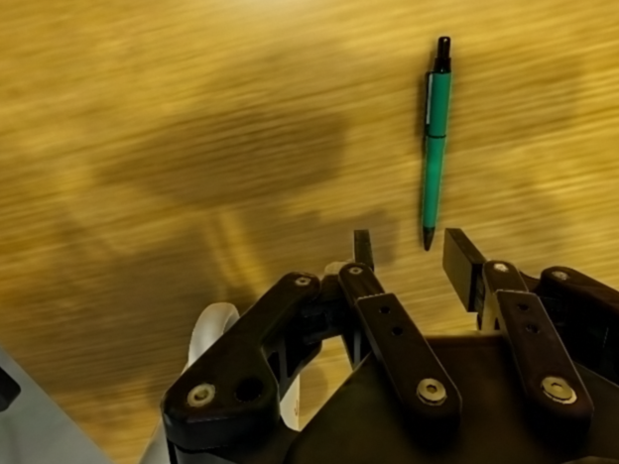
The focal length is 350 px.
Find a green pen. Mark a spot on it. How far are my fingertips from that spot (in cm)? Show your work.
Where the fingertips would meet: pixel (404, 245), depth ≈ 17.1 cm
Green pen: pixel (436, 136), depth ≈ 20.7 cm
Forward = object depth − fingertip depth = 20.7 − 17.1 = 3.6 cm
Right of the fingertips ≈ 2.4 cm
Down from the fingertips ≈ -5.8 cm
Straight-line distance = √(forward² + right² + down²) = √(3.6² + 2.4² + (-5.8)²) = 7.2 cm
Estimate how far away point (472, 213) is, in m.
0.24
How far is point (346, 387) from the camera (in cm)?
7.8
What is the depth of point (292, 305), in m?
0.10
